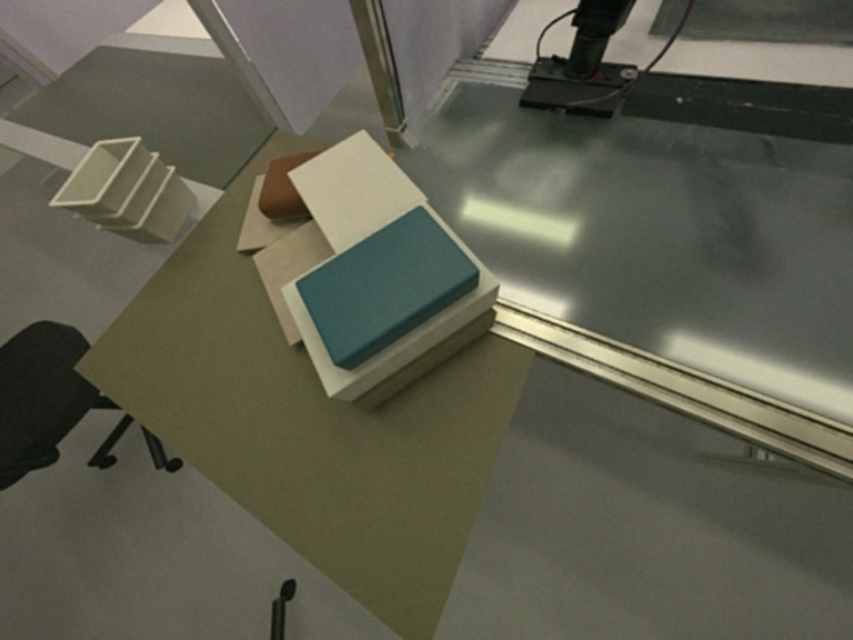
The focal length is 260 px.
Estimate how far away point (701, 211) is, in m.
0.397
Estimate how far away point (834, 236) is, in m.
0.355
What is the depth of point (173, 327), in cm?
47.2
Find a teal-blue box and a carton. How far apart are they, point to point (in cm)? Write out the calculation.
Teal-blue box: at (403, 260), depth ≈ 27.1 cm
Carton: at (448, 347), depth ≈ 32.8 cm
Difference across the image ≈ 11.0 cm
Depth difference = 32.8 − 27.1 = 5.7 cm
Total distance = √(difference across the image² + depth difference²) = √(11.0² + 5.7²) = 12.4 cm
